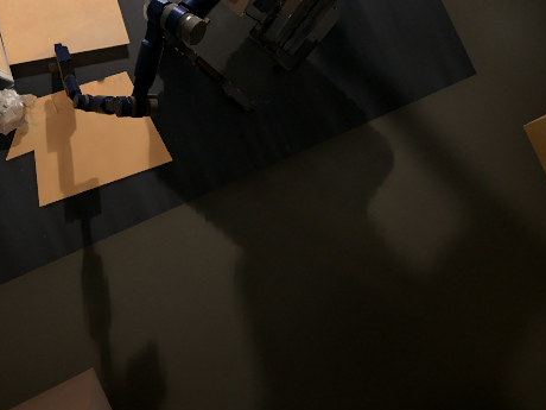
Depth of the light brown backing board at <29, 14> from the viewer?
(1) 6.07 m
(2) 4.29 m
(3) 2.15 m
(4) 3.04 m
(3)

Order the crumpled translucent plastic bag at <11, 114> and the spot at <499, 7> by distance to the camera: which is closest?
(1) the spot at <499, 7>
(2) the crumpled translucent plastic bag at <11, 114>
(2)

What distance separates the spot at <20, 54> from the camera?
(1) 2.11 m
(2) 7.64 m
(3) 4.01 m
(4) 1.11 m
(1)

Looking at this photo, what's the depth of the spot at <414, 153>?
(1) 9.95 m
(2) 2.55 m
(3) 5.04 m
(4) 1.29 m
(2)

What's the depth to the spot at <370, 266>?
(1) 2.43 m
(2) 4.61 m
(1)

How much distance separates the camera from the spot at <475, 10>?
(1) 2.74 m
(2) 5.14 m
(1)

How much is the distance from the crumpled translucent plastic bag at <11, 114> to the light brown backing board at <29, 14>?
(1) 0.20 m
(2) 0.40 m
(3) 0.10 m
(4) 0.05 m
(2)

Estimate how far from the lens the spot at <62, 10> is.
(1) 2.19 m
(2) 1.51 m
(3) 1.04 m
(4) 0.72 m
(1)

